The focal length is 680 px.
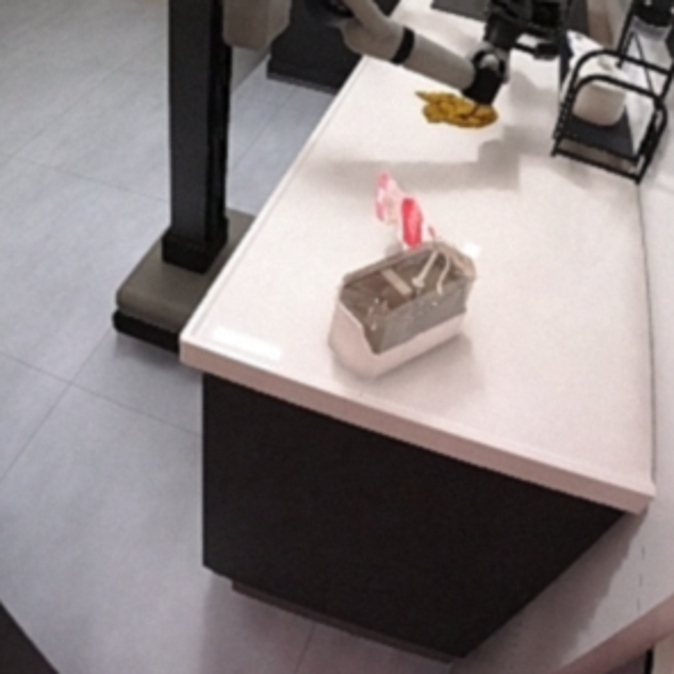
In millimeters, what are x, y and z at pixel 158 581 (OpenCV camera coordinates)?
(-376, 540, 1389)

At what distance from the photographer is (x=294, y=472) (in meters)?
0.950

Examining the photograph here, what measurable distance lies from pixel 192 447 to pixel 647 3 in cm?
137.2

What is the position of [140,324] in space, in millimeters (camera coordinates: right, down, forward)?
(-508, -29, 1712)

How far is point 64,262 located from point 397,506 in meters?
1.463

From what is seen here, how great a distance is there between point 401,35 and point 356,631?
115.4cm

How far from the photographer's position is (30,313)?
1821 mm

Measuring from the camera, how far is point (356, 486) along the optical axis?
927 millimetres

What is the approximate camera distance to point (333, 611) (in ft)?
4.228

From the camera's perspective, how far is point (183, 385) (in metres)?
1.748

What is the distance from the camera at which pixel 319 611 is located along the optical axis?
1311 mm

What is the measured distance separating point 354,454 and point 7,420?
1.106 metres

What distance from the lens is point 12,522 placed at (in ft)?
4.612

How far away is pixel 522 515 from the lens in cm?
86.5
